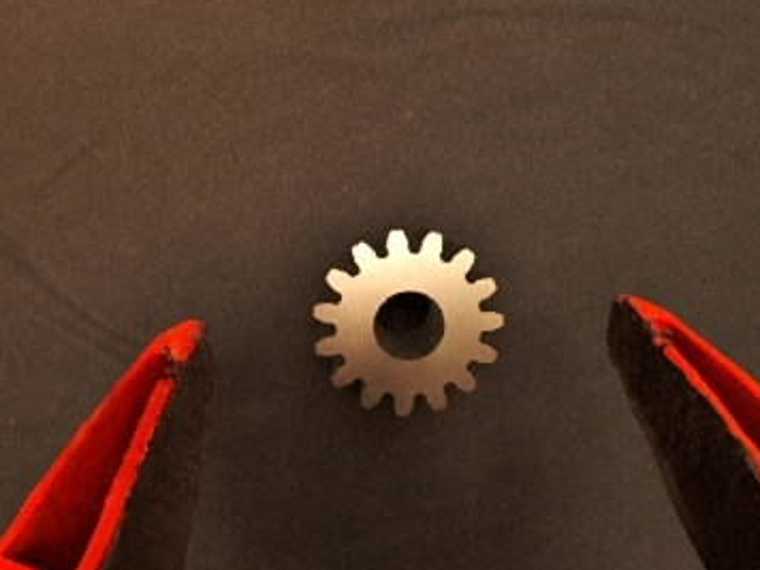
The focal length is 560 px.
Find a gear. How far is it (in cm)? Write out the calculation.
Location: (423, 349)
Edge pixels: (360, 380), (464, 245)
Apparent size = √((464 - 360)² + (380 - 245)²) = 170 px
Real size ≈ 3.7 cm
Distance from the camera = focal length · real size / apparent size = 560 · 3.7 / 170 = 12.2 cm
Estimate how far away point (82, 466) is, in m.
0.06
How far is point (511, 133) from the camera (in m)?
0.14
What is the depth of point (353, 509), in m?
0.15
